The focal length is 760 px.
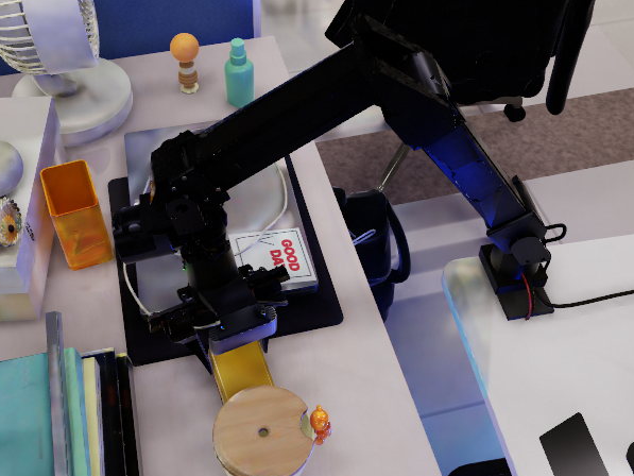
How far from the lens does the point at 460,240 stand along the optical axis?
2.010 m

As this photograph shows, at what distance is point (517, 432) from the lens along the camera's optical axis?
885mm

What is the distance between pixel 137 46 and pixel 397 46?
0.676m

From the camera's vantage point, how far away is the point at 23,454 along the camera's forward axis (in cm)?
75.0

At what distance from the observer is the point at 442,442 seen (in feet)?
5.467

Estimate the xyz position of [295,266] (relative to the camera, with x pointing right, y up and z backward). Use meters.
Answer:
(-0.028, -0.036, -0.989)

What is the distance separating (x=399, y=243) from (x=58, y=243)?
0.721 metres

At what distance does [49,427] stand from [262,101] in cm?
39.2

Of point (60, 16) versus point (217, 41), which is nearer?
point (60, 16)

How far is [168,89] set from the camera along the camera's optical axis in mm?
1230

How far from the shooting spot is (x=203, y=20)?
1272 mm

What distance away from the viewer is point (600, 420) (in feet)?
2.948

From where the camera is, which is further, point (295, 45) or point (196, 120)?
point (295, 45)

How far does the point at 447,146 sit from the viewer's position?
0.767m

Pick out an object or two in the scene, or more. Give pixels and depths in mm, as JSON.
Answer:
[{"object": "wooden lid", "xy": [239, 429], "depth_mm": 791}, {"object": "white fan", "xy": [96, 96], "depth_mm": 1159}, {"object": "orange-yellow canister", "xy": [85, 211], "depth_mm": 927}]

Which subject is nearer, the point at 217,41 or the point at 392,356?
the point at 392,356

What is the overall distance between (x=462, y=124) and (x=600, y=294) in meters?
0.385

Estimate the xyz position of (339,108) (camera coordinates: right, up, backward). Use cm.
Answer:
(2.1, 11.9, -70.3)
